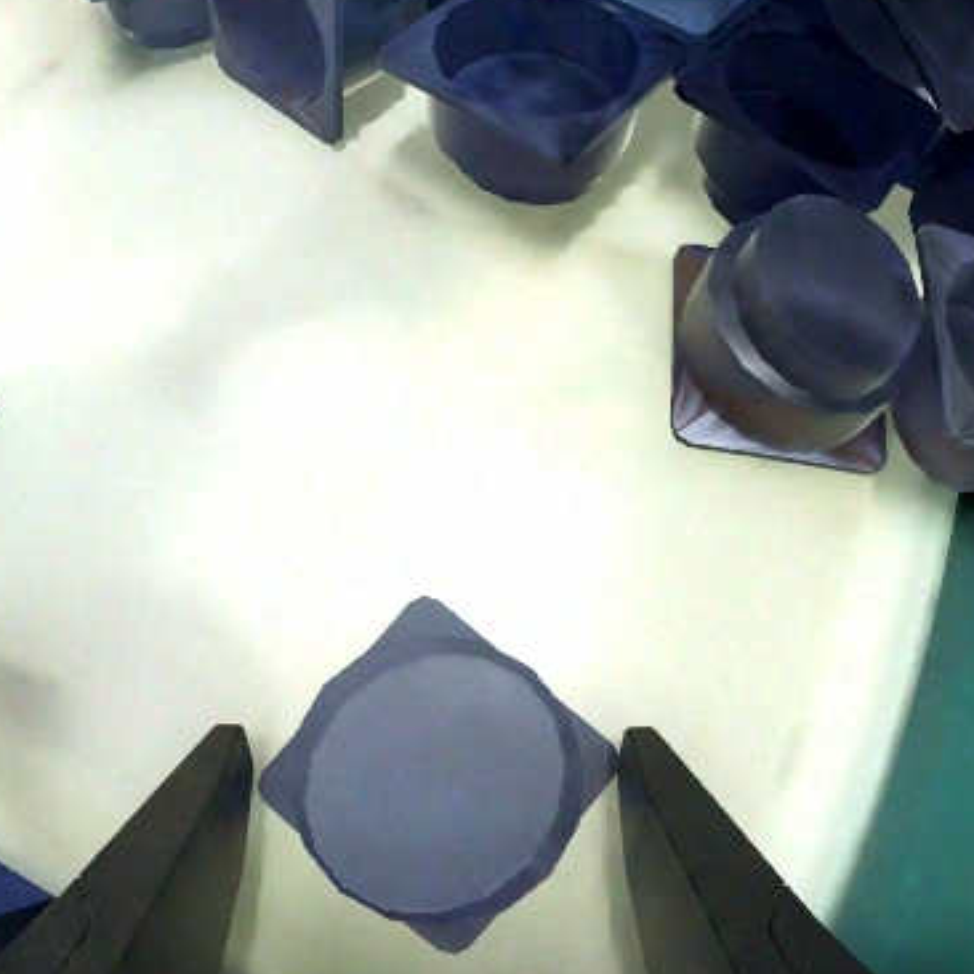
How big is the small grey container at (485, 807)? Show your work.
True size: about 4.0 cm
Opposite edges: (328, 681), (544, 880)
Size in the image = sqrt((544 - 328)^2 + (880 - 681)^2) = 294 px
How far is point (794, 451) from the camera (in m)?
0.134
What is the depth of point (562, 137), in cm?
11.9
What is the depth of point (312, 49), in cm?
15.9
